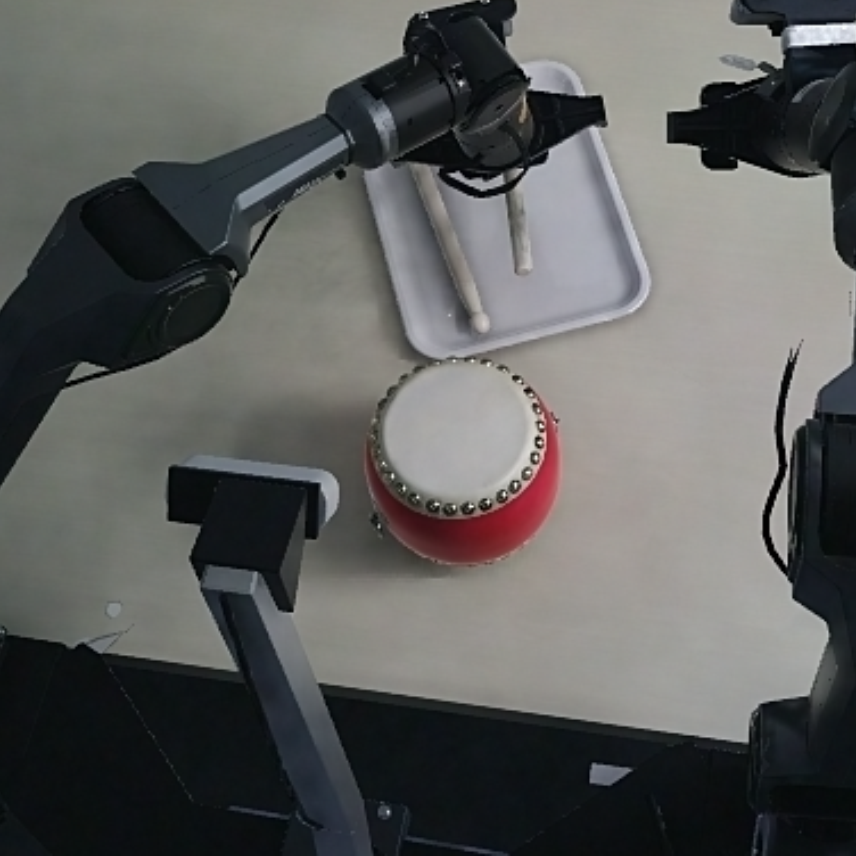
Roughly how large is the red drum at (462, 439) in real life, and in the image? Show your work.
Physical size ~ 14.5 cm
Opposite edges: (462, 359), (462, 566)
Size in the image = 566 - 359 = 207 px
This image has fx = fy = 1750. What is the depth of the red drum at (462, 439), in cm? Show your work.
Distance from the camera = focal length * physical size / size in the image = 1750 * 14.5 / 207 = 122.6 cm
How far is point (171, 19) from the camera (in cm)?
154.6
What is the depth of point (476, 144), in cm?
123.9
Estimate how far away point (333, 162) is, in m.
1.090
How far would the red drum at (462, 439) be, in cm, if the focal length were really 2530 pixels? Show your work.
Distance from the camera = focal length * physical size / size in the image = 2530 * 14.5 / 207 = 177.2 cm
